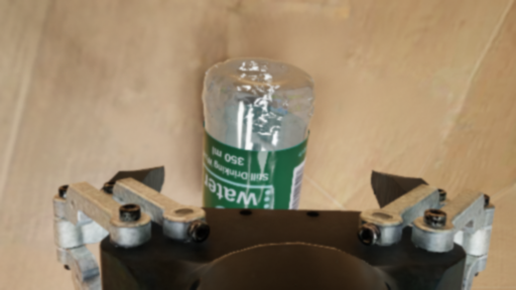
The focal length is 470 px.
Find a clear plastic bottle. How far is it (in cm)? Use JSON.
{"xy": [269, 118], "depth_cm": 21.5}
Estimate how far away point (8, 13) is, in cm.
20.2
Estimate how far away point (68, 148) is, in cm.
24.1
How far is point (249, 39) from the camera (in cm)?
25.5
